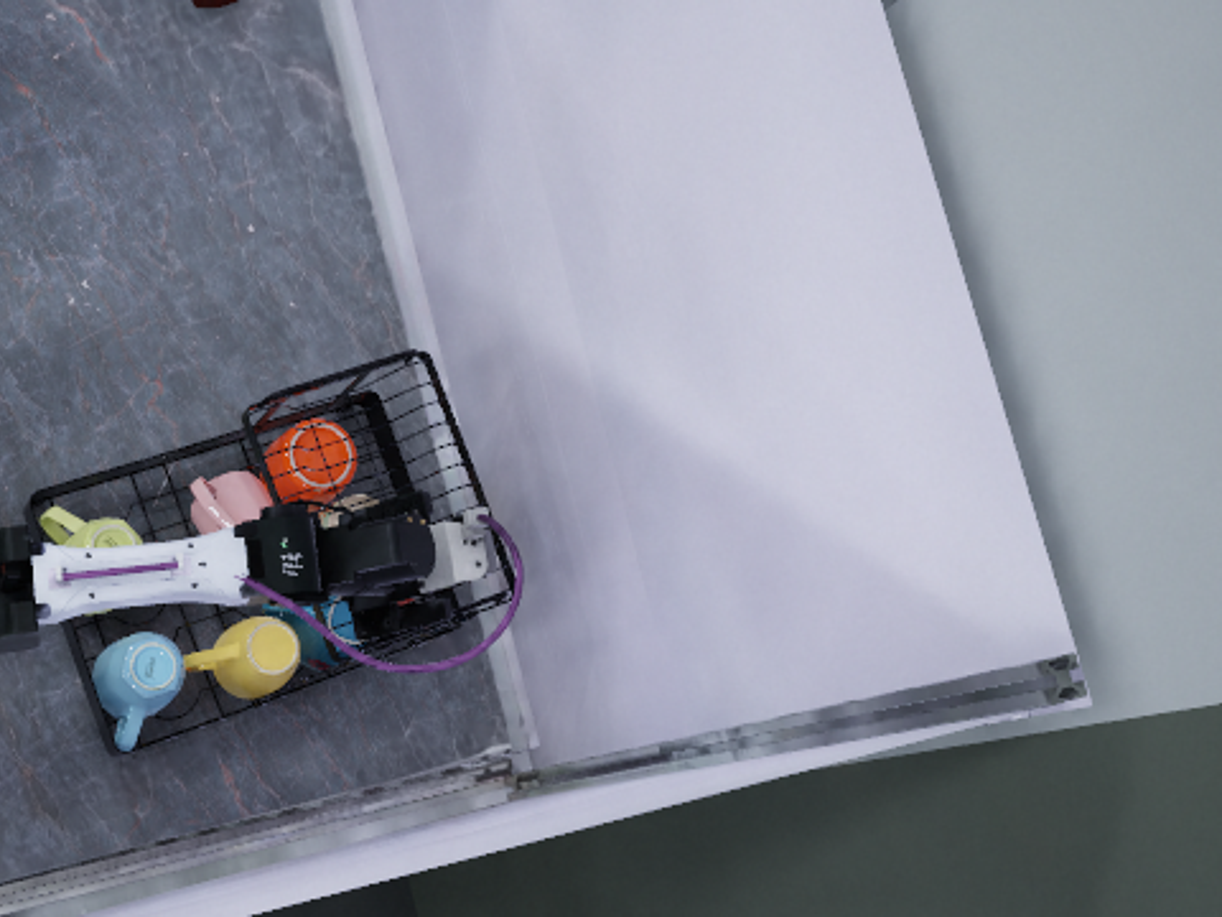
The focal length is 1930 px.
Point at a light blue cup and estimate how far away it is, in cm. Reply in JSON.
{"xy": [136, 663], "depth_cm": 190.0}
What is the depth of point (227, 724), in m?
2.05
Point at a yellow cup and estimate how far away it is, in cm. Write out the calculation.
Position in the image: (273, 663)
Opposite edges: (227, 629), (267, 692)
Apparent span = √((267 − 227)² + (692 − 629)²) = 75 px
Actual span ≈ 7.8 cm
Depth = focal length × actual span / apparent span = 1930 × 7.8 / 75 = 200.7 cm
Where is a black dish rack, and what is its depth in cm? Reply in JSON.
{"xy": [380, 439], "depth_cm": 214.5}
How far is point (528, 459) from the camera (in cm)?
207.4
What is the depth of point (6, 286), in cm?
208.7
